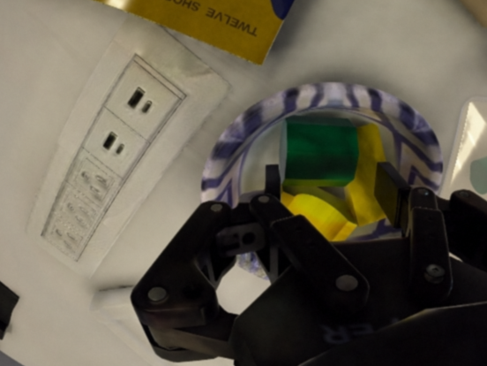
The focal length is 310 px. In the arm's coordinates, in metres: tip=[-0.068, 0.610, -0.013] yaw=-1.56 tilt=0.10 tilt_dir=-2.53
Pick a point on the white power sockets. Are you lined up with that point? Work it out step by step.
White power sockets: pixel (175, 93)
Spot straight below the gripper: (315, 151)
Offset right in the image ≈ -0.089 m
Offset up in the image ≈ 0.042 m
Image right, in the arm's axes = (cos(yaw), sin(yaw)) = (cos(-1.56), sin(-1.56)) = (0.011, -1.000)
Image up, in the arm's axes = (-sin(yaw), cos(yaw)) = (1.000, 0.011)
Move = offset right × image right + offset up × image up = -0.089 × (0.011, -1.000) + 0.042 × (1.000, 0.011) = (0.041, 0.089) m
Goal = tip + move = (-0.068, 0.610) + (0.041, 0.089) = (-0.027, 0.699) m
Distance to move = √(0.041² + 0.089²) = 0.098 m
Lined up (within 0.02 m)? 0.098 ≥ 0.02, so no
